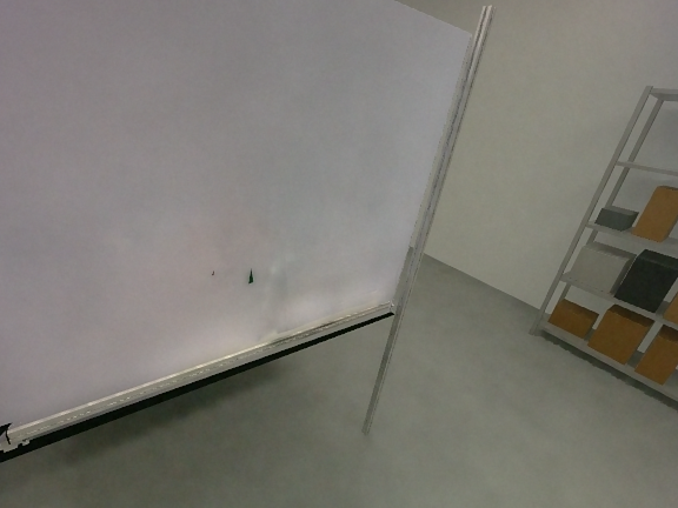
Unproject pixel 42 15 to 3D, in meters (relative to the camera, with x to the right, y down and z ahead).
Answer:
(-0.431, -0.345, 0.468)

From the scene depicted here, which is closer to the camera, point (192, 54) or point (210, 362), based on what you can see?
point (192, 54)

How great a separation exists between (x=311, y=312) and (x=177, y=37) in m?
0.801

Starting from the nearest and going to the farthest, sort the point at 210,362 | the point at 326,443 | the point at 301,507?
the point at 210,362 → the point at 301,507 → the point at 326,443

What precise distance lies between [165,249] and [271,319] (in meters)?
0.393

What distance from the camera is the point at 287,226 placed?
2.961 feet

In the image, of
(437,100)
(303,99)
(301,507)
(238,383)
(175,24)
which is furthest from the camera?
(238,383)

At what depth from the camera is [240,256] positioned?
84.9 cm

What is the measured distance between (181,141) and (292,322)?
62.9cm

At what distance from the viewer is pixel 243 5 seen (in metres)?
0.625

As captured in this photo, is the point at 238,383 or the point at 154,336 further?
the point at 238,383

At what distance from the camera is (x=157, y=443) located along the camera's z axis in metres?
1.447

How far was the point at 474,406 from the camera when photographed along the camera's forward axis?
1.983m

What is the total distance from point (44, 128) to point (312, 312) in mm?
807

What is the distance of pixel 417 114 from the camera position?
1034mm

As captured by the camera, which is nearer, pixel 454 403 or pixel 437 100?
pixel 437 100

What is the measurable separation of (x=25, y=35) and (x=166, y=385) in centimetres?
75.8

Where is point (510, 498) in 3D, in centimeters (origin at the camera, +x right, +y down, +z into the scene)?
(74.1, 107.0, 152.6)

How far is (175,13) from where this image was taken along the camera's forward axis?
566 millimetres

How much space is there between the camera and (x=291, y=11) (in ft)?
2.242

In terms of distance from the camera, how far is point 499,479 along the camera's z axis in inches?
62.93

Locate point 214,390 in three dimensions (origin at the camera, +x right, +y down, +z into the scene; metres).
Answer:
(-0.664, 0.723, 1.755)

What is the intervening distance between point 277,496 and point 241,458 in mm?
226
